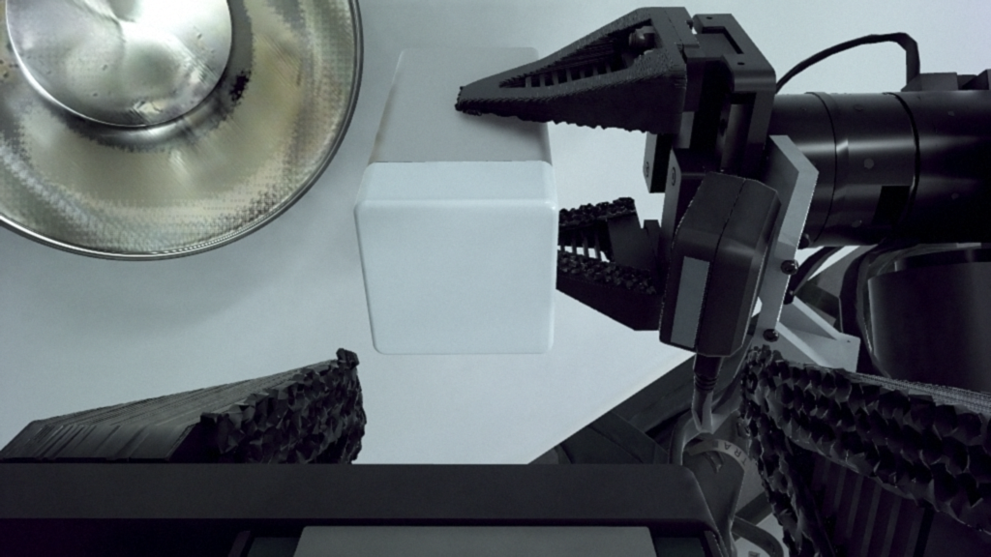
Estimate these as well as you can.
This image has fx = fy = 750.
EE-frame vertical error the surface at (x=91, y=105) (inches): 1.1 up
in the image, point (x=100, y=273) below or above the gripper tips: above
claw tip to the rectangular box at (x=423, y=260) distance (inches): 3.3
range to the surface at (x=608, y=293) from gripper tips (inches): 5.3
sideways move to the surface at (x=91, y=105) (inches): 7.6 left
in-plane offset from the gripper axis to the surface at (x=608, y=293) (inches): 1.2 right / 1.2 down
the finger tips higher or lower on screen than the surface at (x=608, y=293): lower
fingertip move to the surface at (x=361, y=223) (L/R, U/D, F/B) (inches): 2.0 left / 0.5 up / 2.8 forward
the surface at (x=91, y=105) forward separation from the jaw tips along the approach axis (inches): 8.0
